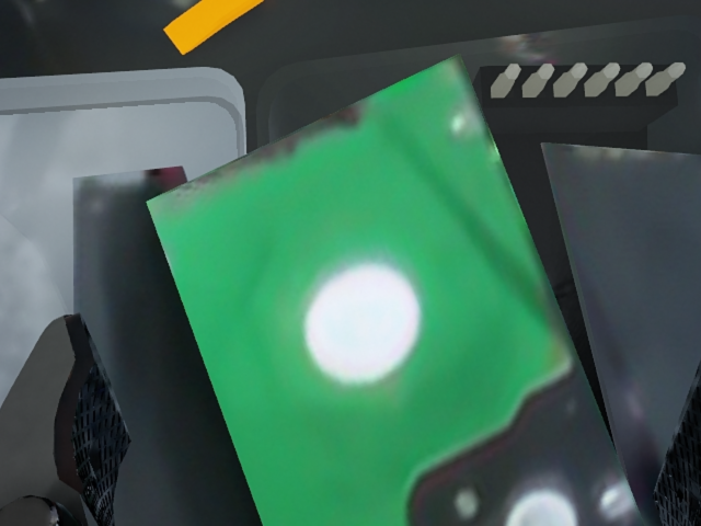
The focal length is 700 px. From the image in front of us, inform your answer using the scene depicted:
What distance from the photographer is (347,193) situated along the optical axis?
138 millimetres

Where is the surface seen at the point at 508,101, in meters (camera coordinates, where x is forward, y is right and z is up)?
(0.170, 0.038, 0.039)

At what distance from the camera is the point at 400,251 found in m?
0.14

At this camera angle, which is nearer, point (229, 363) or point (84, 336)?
point (84, 336)

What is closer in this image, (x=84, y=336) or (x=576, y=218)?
(x=84, y=336)

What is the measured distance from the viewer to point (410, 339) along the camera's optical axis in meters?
0.14

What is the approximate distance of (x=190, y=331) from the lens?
0.14 meters

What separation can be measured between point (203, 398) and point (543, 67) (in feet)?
0.34

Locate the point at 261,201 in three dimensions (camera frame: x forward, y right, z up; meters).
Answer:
(0.137, -0.017, 0.012)

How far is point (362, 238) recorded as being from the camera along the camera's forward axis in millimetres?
137

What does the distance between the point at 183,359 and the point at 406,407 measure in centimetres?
4.6

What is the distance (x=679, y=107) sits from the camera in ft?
0.59

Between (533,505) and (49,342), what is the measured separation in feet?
0.30

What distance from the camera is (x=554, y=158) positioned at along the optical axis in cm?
15.2

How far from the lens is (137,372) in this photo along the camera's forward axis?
0.14 metres

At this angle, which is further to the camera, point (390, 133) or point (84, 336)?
point (390, 133)

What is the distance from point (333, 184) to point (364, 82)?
1.63 inches
